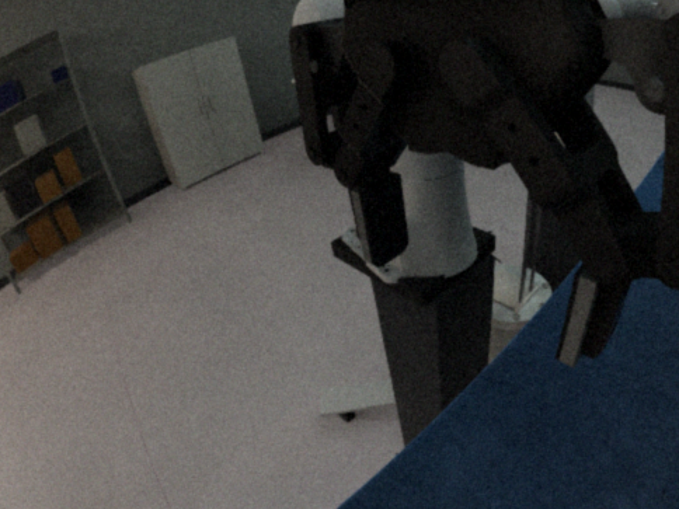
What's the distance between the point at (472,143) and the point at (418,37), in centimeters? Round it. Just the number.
3

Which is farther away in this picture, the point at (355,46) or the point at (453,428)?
point at (453,428)

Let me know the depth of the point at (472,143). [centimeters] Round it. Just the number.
10

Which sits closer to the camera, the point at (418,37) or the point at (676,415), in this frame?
point at (418,37)

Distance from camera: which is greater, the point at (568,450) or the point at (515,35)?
point at (568,450)

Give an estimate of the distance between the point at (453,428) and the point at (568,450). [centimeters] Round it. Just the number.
12

